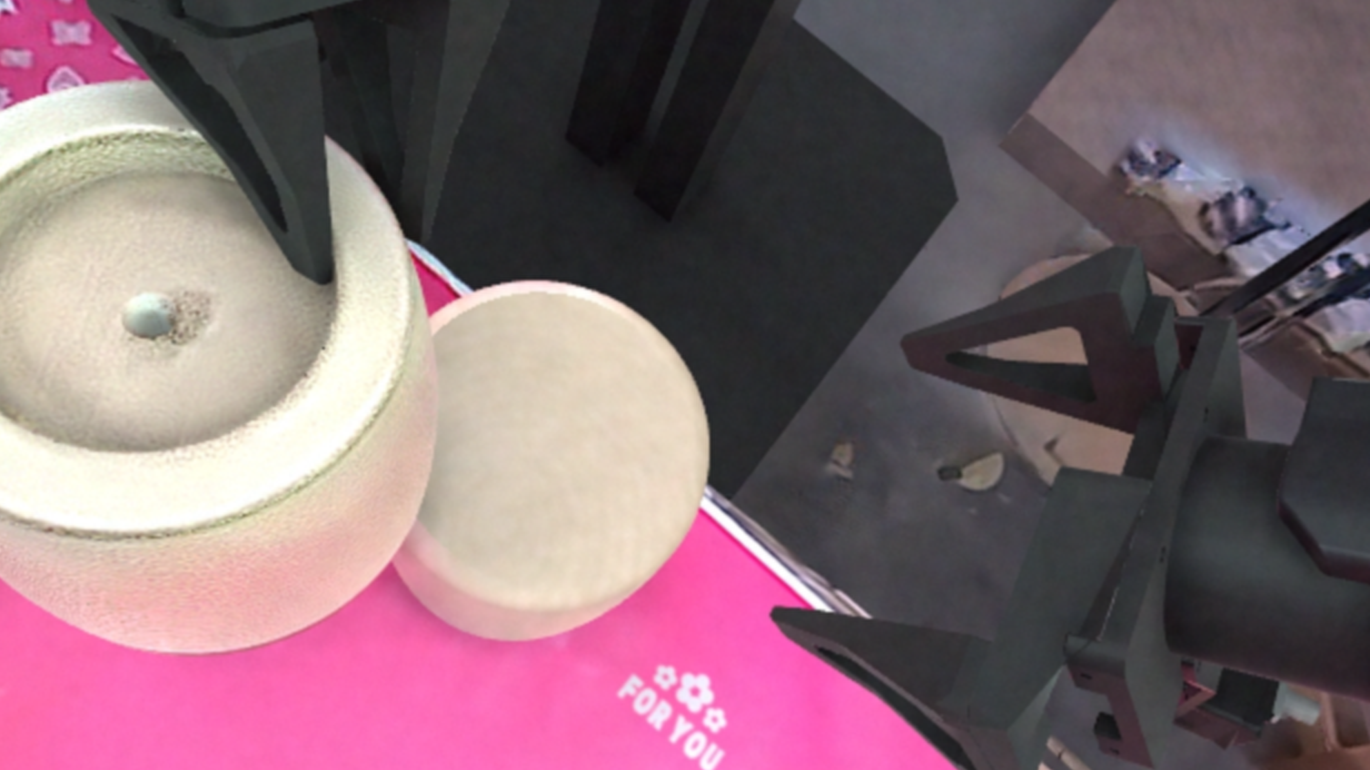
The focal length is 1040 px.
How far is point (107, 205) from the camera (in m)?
0.272
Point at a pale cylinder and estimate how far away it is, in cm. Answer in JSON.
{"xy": [114, 265], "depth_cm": 26.7}
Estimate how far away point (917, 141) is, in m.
1.247
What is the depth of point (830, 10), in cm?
162.7
